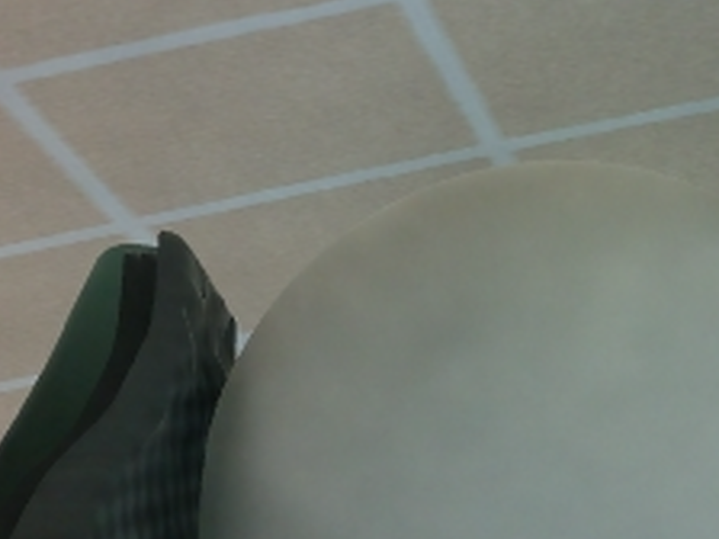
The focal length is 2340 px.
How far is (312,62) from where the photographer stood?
0.266 metres

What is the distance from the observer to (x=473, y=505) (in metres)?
0.110

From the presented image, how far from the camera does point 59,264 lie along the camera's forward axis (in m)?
0.309

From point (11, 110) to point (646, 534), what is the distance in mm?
174

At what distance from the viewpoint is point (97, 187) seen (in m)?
0.290

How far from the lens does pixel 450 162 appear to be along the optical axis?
0.291 meters

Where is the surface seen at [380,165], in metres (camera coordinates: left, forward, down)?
(-0.003, 0.290, -0.013)

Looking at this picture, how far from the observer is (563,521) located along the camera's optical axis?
109 millimetres

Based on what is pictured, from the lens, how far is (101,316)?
0.127m

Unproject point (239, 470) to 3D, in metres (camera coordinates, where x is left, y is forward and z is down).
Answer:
(0.006, 0.120, 0.010)

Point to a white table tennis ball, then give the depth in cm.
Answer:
(563, 457), 11.0 cm

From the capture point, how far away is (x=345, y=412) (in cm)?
11.5
